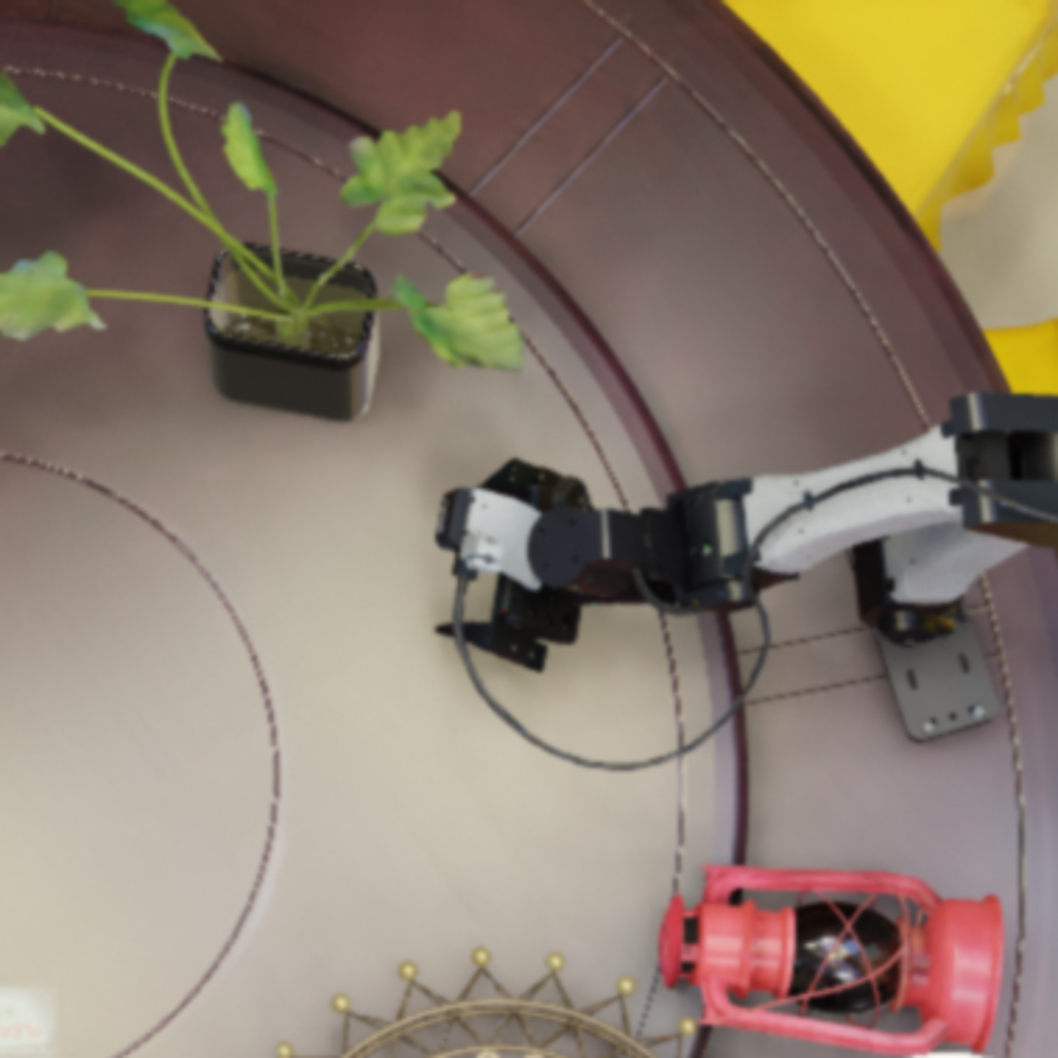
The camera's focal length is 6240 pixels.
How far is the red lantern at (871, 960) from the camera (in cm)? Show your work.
Actual size ≈ 24.4 cm
Edge pixels: (661, 925), (1001, 982)
Apparent size = √((1001 − 661)² + (982 − 925)²) = 345 px
Distance from the camera = focal length × actual size ÷ apparent size = 6240 × 24.4 ÷ 345 = 441.3 cm
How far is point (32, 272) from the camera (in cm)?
432.2
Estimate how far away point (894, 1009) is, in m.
4.457
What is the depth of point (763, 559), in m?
4.288
